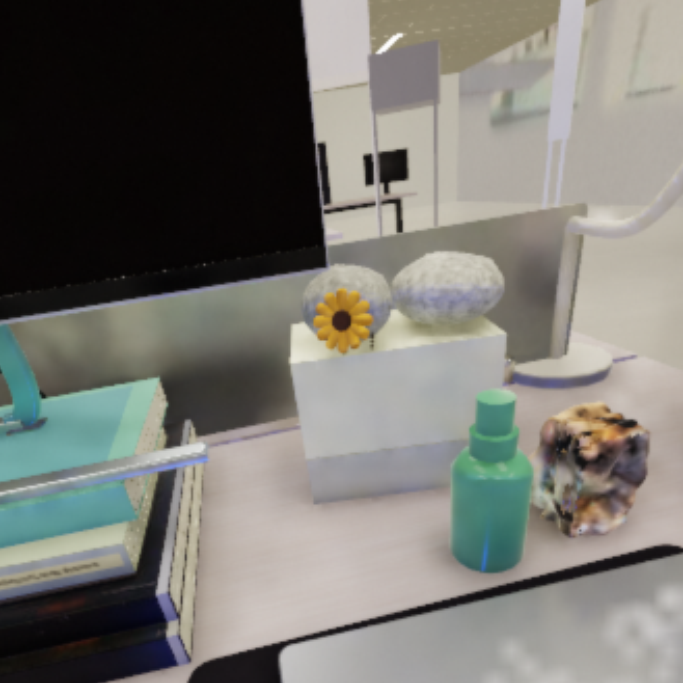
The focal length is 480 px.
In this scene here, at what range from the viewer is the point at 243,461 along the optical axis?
1.474ft

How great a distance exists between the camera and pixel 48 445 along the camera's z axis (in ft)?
1.01

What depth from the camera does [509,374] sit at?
55.9 centimetres

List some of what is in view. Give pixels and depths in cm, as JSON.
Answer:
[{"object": "ornament", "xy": [362, 306], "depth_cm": 30.5}, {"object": "green bottle", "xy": [488, 515], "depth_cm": 26.4}]

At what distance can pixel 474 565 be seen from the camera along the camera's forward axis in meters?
0.28

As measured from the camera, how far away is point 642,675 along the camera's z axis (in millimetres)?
182

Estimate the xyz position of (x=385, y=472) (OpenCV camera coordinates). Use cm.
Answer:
(3.2, 12.1, 36.4)

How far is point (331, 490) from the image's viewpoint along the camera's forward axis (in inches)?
14.33

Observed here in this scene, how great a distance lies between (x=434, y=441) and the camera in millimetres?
361

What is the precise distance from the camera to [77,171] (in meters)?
0.27

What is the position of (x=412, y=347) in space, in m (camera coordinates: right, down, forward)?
(0.045, 0.023, 0.343)
